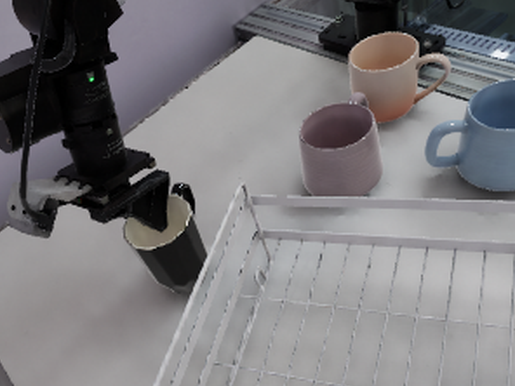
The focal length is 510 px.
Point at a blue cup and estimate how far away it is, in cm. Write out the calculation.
Position in the image: (496, 145)
Edges: (484, 187), (503, 80)
Apparent size = sqrt((503 - 484)^2 + (187 - 80)^2) = 109 px
Actual size ≈ 12.3 cm
Distance from the camera = focal length * actual size / apparent size = 510 * 12.3 / 109 = 57.6 cm
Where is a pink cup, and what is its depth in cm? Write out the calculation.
Position in the image: (369, 59)
Edges: (367, 38), (420, 100)
Apparent size = sqrt((420 - 367)^2 + (100 - 38)^2) = 82 px
Actual size ≈ 11.4 cm
Distance from the camera = focal length * actual size / apparent size = 510 * 11.4 / 82 = 70.9 cm
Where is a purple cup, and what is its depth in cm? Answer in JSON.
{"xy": [345, 127], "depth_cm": 68.7}
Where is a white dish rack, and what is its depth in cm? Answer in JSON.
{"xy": [420, 242], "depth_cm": 53.6}
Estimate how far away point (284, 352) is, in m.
0.572
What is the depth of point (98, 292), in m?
0.716
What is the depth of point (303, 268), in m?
0.630
